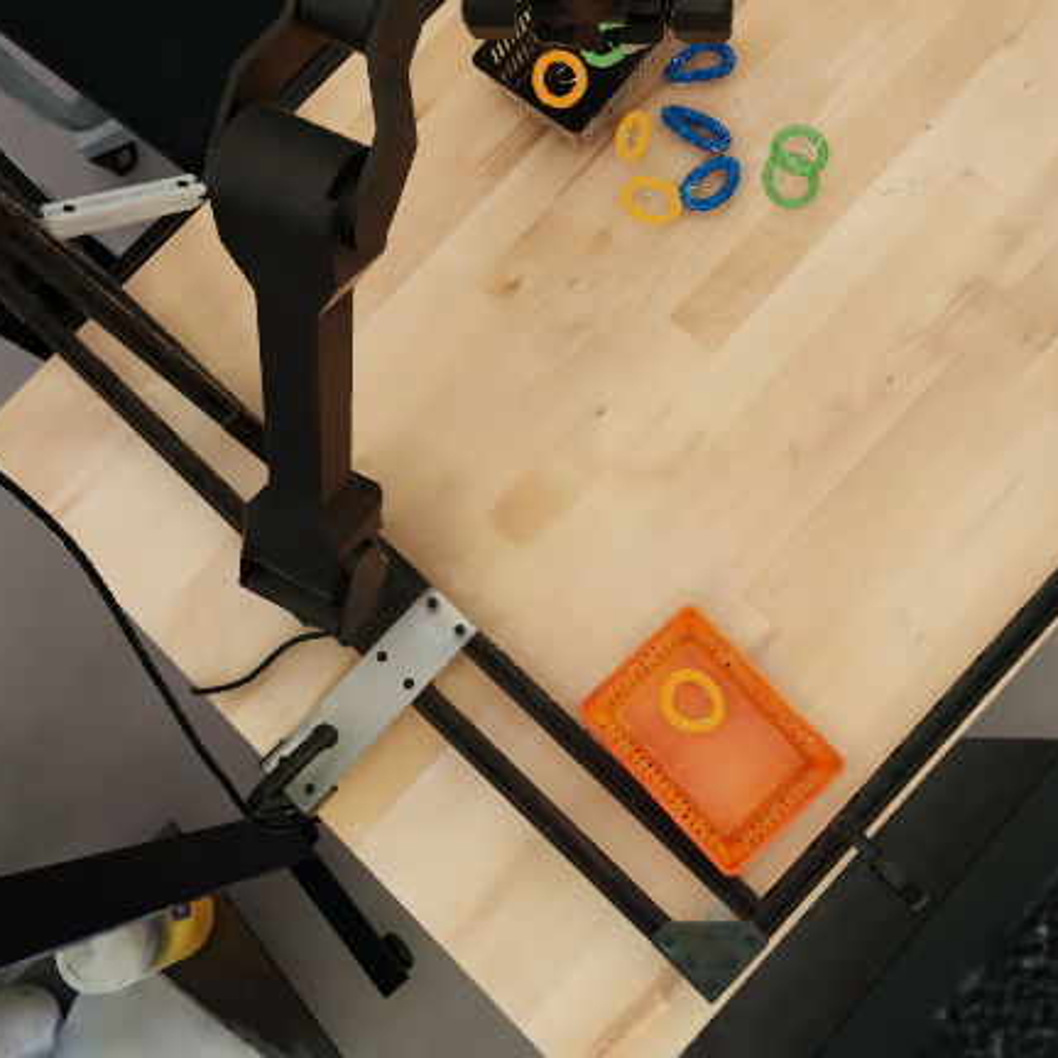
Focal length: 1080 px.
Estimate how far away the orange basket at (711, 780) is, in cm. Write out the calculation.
Actual span ≈ 15.6 cm
Edge pixels: (631, 656), (790, 822)
Span in the image = sqrt((790 - 631)^2 + (822 - 656)^2) = 230 px
Depth = focal length * actual span / span in the image = 1080 * 15.6 / 230 = 73.3 cm
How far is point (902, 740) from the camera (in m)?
0.786
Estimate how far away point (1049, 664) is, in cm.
158.9
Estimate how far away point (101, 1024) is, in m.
1.515
